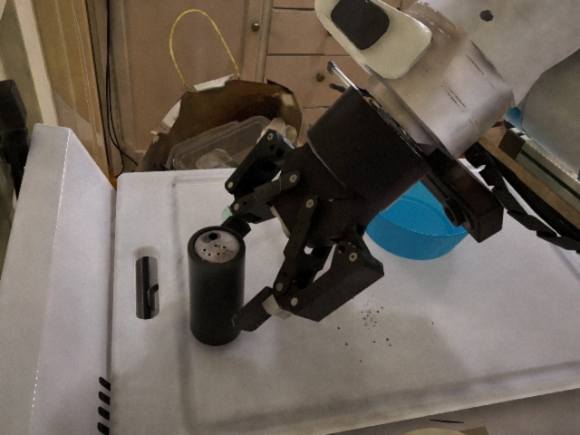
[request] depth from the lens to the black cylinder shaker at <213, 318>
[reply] around 34.5 centimetres
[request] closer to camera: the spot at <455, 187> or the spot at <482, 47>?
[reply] the spot at <482, 47>
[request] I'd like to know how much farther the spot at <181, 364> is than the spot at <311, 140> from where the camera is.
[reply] around 5.5 centimetres
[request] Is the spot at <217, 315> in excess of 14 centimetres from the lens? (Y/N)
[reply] Y
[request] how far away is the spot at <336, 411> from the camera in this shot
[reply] around 34.8 centimetres
